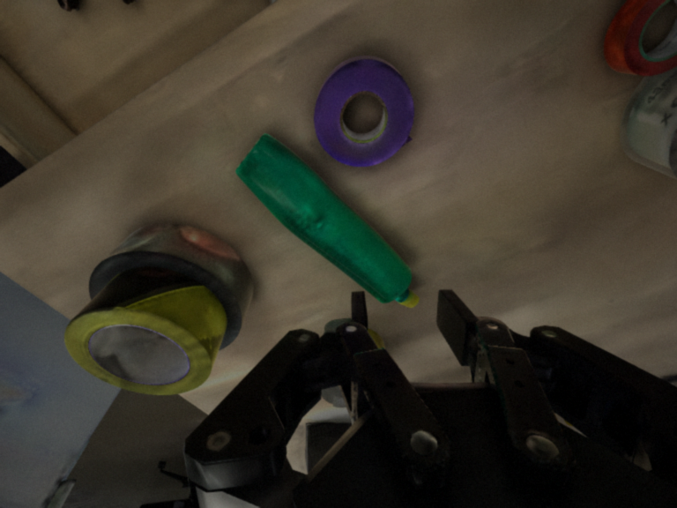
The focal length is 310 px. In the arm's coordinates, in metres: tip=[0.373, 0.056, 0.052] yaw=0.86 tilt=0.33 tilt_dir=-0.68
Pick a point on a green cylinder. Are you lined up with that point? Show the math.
Green cylinder: pixel (333, 220)
Where the gripper would land: (375, 199)
Gap right in the image ≈ -0.038 m
Gap up in the image ≈ -0.005 m
Image right, in the arm's axes = (cos(yaw), sin(yaw)) = (cos(0.86), sin(0.86)) = (0.652, 0.758)
Image up, in the arm's axes = (-sin(yaw), cos(yaw)) = (-0.758, 0.652)
Move = gap right × image right + gap up × image up = -0.038 × (0.652, 0.758) + (-0.005) × (-0.758, 0.652) = (-0.021, -0.032) m
Target = tip + move = (0.373, 0.056) + (-0.021, -0.032) = (0.352, 0.024) m
Length of the move = √((-0.021)² + (-0.032)²) = 0.038 m
Lined up (within 0.02 m)? 0.038 ≥ 0.02, so no
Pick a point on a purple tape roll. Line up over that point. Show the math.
Purple tape roll: pixel (334, 131)
Where the gripper would land: (375, 199)
Gap right in the image ≈ -0.035 m
Gap up in the image ≈ 0.064 m
Image right, in the arm's axes = (cos(yaw), sin(yaw)) = (cos(0.86), sin(0.86)) = (0.652, 0.758)
Image up, in the arm's axes = (-sin(yaw), cos(yaw)) = (-0.758, 0.652)
Move = gap right × image right + gap up × image up = -0.035 × (0.652, 0.758) + 0.064 × (-0.758, 0.652) = (-0.071, 0.015) m
Target = tip + move = (0.373, 0.056) + (-0.071, 0.015) = (0.302, 0.071) m
Length of the move = √((-0.071)² + 0.015²) = 0.073 m
Lined up to begin with (within 0.02 m)? 0.073 ≥ 0.02, so no
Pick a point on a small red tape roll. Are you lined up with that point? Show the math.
Small red tape roll: pixel (636, 19)
Where the gripper would land: (375, 199)
Gap right in the image ≈ 0.152 m
Gap up in the image ≈ 0.123 m
Image right, in the arm's axes = (cos(yaw), sin(yaw)) = (cos(0.86), sin(0.86)) = (0.652, 0.758)
Image up, in the arm's axes = (-sin(yaw), cos(yaw)) = (-0.758, 0.652)
Move = gap right × image right + gap up × image up = 0.152 × (0.652, 0.758) + 0.123 × (-0.758, 0.652) = (0.006, 0.195) m
Target = tip + move = (0.373, 0.056) + (0.006, 0.195) = (0.379, 0.251) m
Length of the move = √(0.006² + 0.195²) = 0.195 m
Lined up (within 0.02 m)? 0.195 ≥ 0.02, so no
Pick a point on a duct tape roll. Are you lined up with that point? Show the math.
Duct tape roll: pixel (234, 295)
Where the gripper would land: (375, 199)
Gap right in the image ≈ -0.133 m
Gap up in the image ≈ -0.072 m
Image right, in the arm's axes = (cos(yaw), sin(yaw)) = (cos(0.86), sin(0.86)) = (0.652, 0.758)
Image up, in the arm's axes = (-sin(yaw), cos(yaw)) = (-0.758, 0.652)
Move = gap right × image right + gap up × image up = -0.133 × (0.652, 0.758) + (-0.072) × (-0.758, 0.652) = (-0.032, -0.148) m
Target = tip + move = (0.373, 0.056) + (-0.032, -0.148) = (0.341, -0.092) m
Length of the move = √((-0.032)² + (-0.148)²) = 0.151 m
Lined up (within 0.02 m)? 0.151 ≥ 0.02, so no
